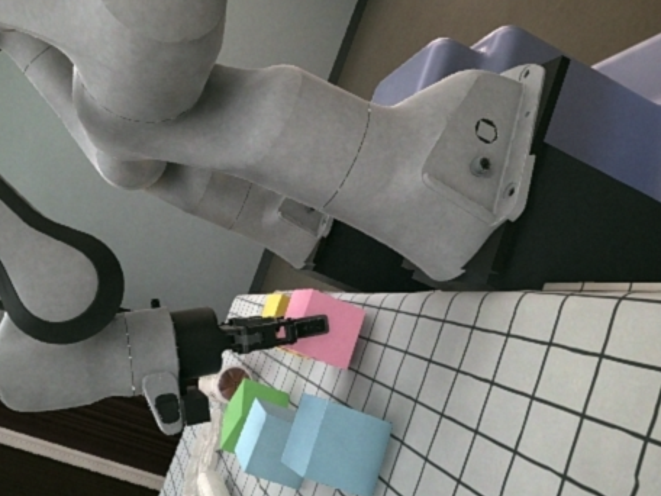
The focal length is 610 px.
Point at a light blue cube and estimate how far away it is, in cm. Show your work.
Position in the image: (319, 430)
Opposite edges: (291, 430), (382, 461)
Apparent size = √((382 - 291)² + (461 - 430)²) = 96 px
Real size ≈ 9.2 cm
Depth = focal length · real size / apparent size = 610 · 9.2 / 96 = 58.5 cm
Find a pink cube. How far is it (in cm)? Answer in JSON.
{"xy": [348, 328], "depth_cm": 69.4}
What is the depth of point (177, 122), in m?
0.533
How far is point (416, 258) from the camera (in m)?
0.579
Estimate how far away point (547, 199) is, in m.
0.548
